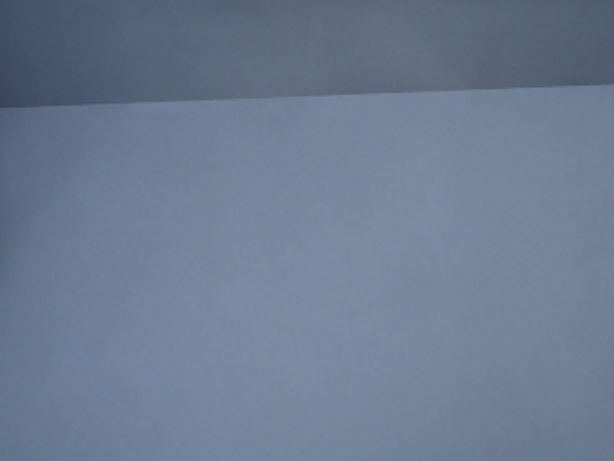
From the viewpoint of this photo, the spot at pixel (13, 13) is 16.3 inches away.
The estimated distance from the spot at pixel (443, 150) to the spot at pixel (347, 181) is 1.3 inches.
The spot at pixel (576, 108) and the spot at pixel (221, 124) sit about 4.6 inches from each other.
